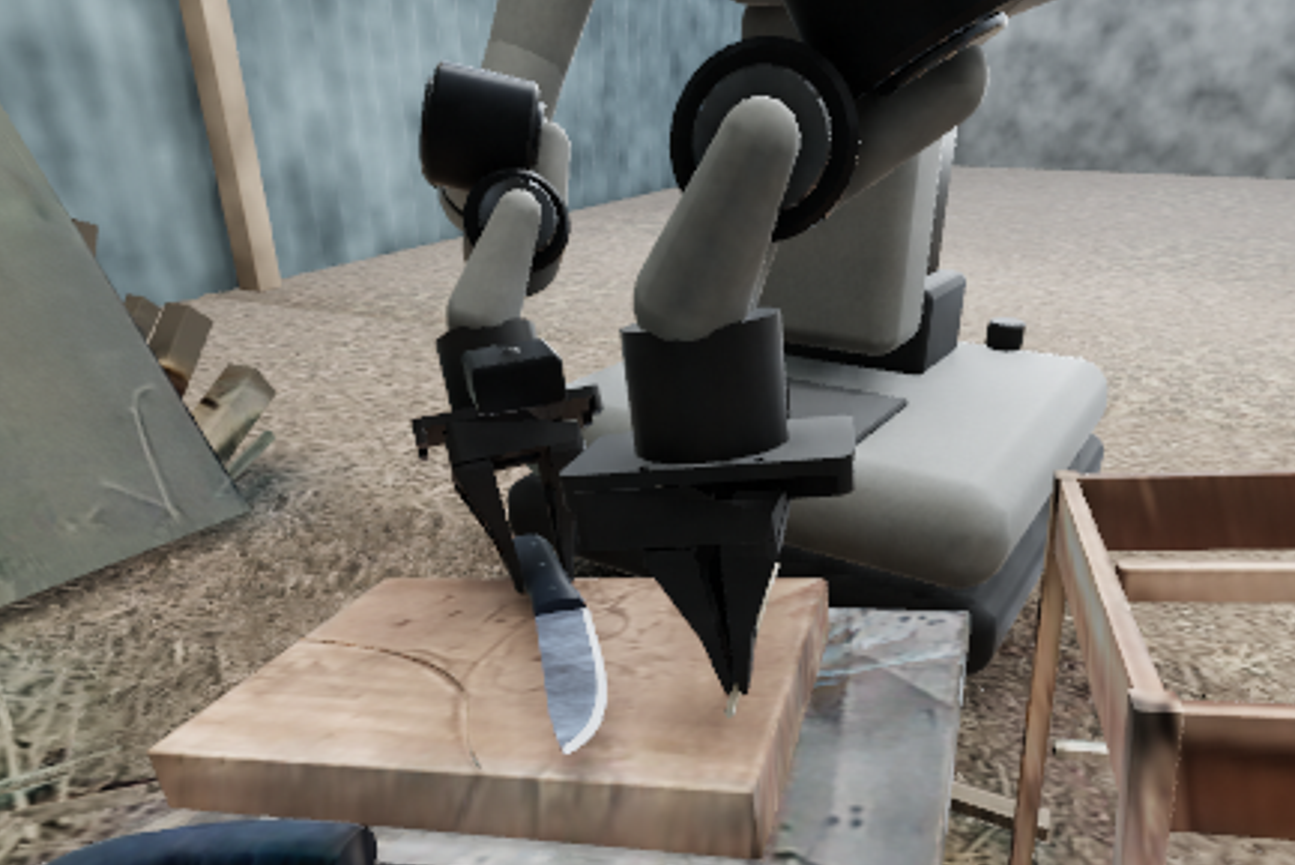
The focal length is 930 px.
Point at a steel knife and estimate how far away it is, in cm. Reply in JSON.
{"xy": [566, 665], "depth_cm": 41.7}
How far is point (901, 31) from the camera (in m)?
0.259
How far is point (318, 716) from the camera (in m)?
0.440
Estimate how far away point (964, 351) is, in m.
1.025
